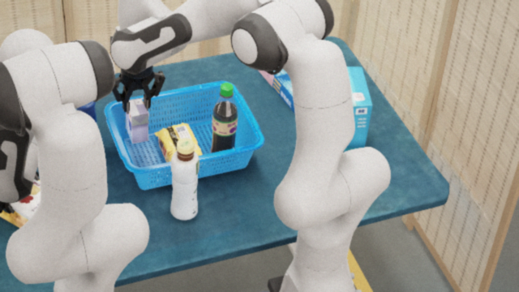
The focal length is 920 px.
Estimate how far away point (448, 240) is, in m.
2.953
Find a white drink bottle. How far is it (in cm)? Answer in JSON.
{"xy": [188, 186], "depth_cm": 211.5}
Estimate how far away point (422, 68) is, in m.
2.863
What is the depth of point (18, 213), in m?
2.099
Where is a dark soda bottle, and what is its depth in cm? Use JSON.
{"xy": [225, 134], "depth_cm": 224.6}
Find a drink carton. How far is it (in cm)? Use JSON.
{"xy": [140, 131], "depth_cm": 225.6}
